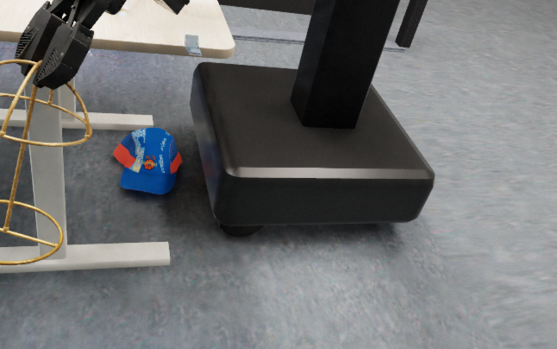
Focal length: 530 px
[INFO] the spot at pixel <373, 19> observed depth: 1.293 m
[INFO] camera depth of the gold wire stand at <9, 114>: 0.625 m
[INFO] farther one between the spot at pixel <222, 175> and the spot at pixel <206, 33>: The spot at pixel <222, 175>
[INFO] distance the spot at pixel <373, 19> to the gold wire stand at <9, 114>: 0.915 m
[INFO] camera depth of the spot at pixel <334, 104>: 1.430 m
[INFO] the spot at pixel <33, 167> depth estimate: 1.045 m
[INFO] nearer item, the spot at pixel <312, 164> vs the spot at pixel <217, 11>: The spot at pixel <217, 11>
